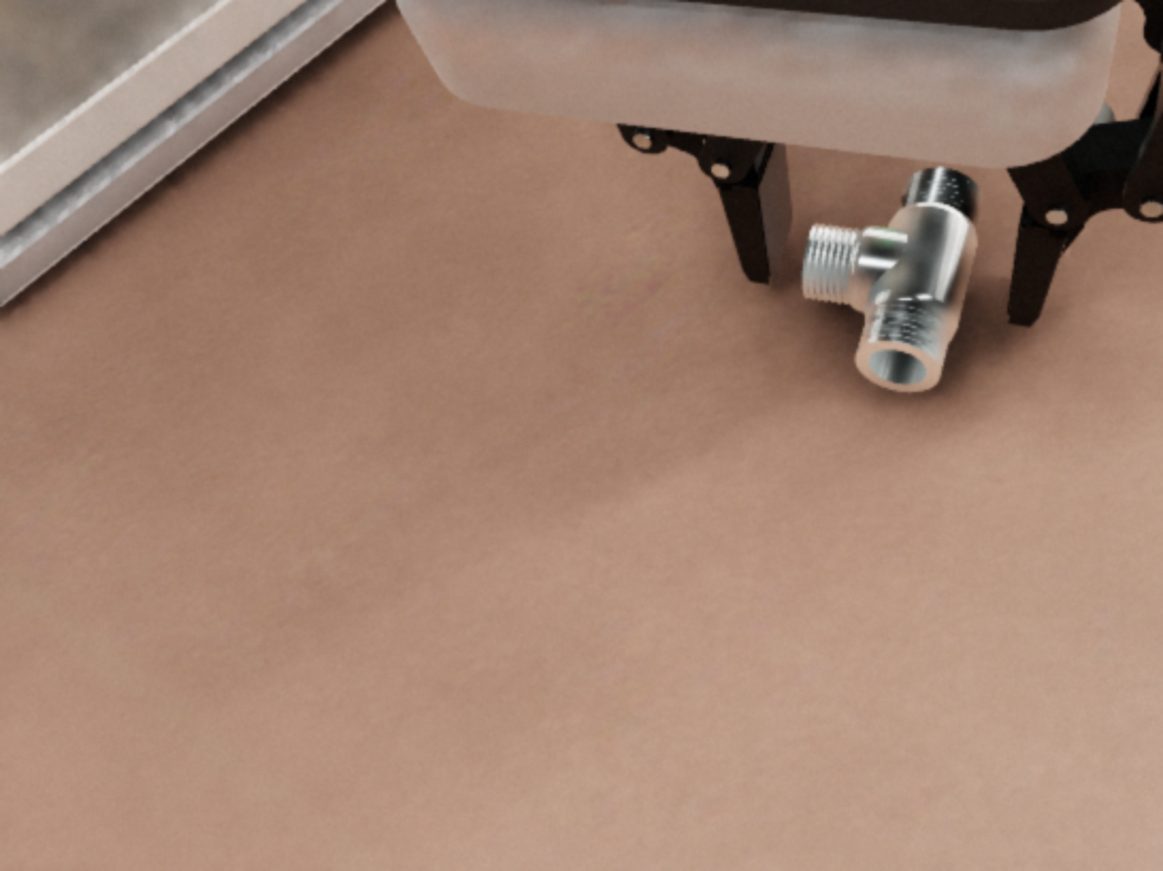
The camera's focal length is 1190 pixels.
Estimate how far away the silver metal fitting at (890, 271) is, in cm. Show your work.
Physical size ≈ 4.0 cm
Opposite edges: (805, 251), (966, 290)
Apparent size = √((966 - 805)² + (290 - 251)²) = 166 px
Distance = focal length · physical size / apparent size = 1190 · 4.0 / 166 = 28.7 cm
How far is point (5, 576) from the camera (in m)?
0.298
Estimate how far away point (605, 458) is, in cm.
29.4
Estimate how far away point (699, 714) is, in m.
0.255
